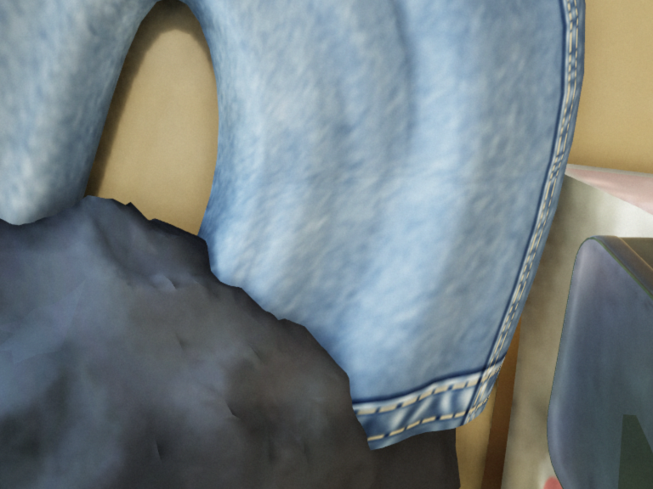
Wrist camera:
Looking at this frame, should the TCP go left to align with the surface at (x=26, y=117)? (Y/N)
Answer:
Y
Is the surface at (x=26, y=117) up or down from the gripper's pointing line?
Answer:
Down
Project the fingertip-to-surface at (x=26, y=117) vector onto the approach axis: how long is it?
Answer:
About 126mm
